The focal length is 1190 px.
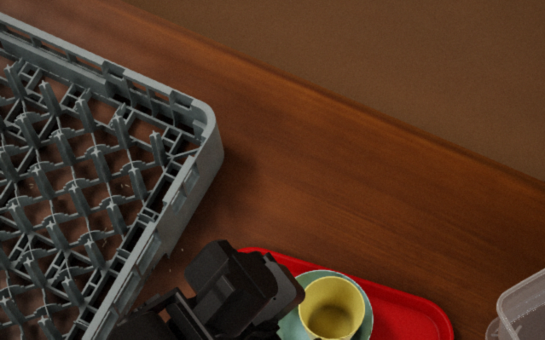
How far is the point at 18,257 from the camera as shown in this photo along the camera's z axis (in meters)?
1.464

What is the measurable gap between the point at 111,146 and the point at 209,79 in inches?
6.44

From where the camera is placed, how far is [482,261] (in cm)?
147.3

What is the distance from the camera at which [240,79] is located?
1580 mm

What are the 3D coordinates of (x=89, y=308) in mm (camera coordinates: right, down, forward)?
(-222, 167, 1438)

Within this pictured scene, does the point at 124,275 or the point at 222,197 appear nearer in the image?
the point at 124,275

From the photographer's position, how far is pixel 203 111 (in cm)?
144.9

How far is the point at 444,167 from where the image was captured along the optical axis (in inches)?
60.03

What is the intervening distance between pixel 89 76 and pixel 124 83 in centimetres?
5.5

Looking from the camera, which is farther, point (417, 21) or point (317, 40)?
point (317, 40)

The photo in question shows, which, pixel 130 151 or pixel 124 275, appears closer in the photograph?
pixel 124 275

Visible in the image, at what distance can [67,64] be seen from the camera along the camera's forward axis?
152.3 centimetres

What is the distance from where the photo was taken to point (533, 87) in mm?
1346

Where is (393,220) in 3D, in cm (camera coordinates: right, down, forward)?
(15.3, 6.4, 149.7)

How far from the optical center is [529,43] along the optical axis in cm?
127.9

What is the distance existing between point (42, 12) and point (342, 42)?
0.441 metres

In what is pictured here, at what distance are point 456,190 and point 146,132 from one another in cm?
40.9
